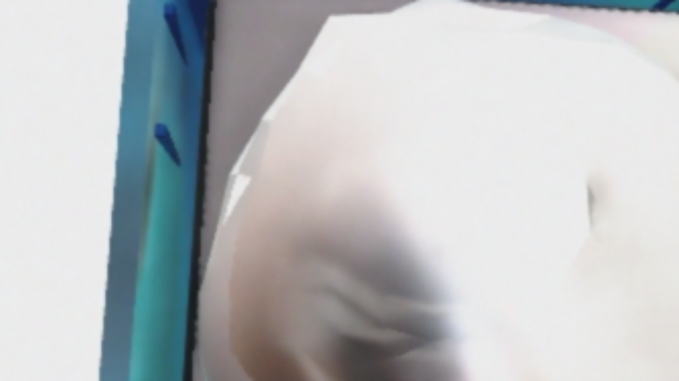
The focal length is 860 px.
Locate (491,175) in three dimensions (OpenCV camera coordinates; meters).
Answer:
(0.026, -0.003, 0.148)

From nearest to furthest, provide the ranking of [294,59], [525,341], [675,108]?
[525,341] < [675,108] < [294,59]

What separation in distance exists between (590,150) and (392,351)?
0.159 feet

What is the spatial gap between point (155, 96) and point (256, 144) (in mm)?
28

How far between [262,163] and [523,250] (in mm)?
50

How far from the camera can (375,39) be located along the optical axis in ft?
0.55

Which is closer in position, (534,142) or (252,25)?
(534,142)

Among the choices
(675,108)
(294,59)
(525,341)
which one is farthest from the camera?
(294,59)

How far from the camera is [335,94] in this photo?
160 millimetres

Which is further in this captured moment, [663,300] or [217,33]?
[217,33]

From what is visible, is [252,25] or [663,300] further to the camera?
[252,25]

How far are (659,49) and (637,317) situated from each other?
84mm

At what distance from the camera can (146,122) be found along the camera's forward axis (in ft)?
0.57

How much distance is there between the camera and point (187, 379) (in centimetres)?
18.4

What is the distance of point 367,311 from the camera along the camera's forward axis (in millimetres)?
144

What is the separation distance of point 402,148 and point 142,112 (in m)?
0.06

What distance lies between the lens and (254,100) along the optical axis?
191mm

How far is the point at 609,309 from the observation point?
141 mm

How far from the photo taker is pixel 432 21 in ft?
0.57

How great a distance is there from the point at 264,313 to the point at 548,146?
56 millimetres

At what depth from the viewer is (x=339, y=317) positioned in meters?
0.15

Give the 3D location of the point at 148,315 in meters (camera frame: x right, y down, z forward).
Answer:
(-0.042, 0.027, 0.186)

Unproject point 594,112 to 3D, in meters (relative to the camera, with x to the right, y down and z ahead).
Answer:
(0.045, -0.014, 0.155)
